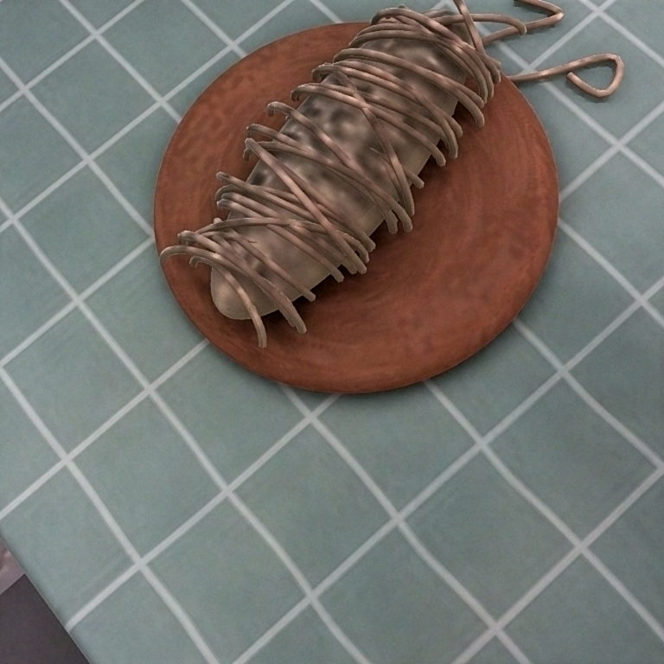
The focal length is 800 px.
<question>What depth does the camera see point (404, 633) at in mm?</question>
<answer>From the viewpoint of this photo, point (404, 633) is 259 mm away.</answer>
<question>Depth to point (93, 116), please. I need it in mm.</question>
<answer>Point (93, 116) lies at roughly 331 mm from the camera.</answer>
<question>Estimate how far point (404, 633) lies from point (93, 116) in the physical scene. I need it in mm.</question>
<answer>The estimated distance from point (404, 633) to point (93, 116) is 235 mm.</answer>
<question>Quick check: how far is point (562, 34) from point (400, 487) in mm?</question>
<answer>Point (400, 487) lies at a distance from point (562, 34) of about 191 mm.</answer>
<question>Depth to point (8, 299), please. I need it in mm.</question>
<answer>In camera coordinates, point (8, 299) has a depth of 310 mm.</answer>
